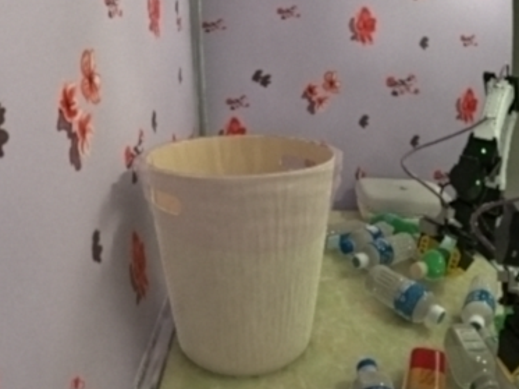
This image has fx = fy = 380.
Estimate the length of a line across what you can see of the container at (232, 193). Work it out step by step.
Physical span: about 22.7 cm
Opposite edges: (145, 193), (334, 193)
Span in the image = 334 - 145 = 189 px
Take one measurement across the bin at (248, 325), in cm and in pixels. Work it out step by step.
Physical span: about 20.5 cm
Opposite edges: (169, 298), (315, 302)
Span in the image = sqrt((315 - 169)^2 + (302 - 298)^2) = 146 px
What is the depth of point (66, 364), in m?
0.34
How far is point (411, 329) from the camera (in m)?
0.60
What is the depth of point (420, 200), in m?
0.96
